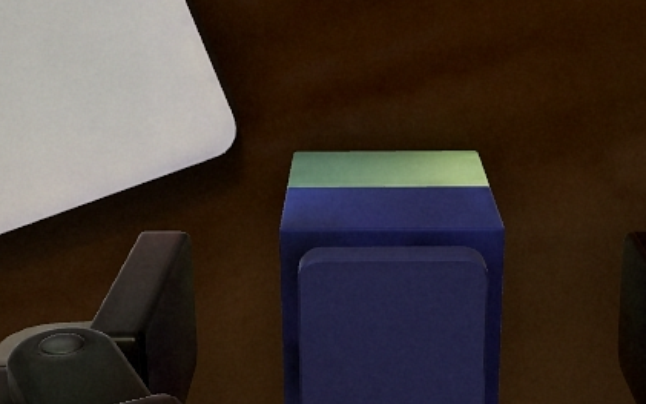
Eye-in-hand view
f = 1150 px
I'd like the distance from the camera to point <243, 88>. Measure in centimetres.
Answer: 19.5 cm, roughly.
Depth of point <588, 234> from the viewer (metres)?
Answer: Estimated at 0.202 m.
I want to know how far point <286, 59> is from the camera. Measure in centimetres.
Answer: The depth is 19.3 cm.
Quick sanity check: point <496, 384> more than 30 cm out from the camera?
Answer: No
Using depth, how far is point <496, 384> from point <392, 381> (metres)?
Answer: I'd say 0.016 m.
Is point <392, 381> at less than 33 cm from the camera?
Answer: Yes
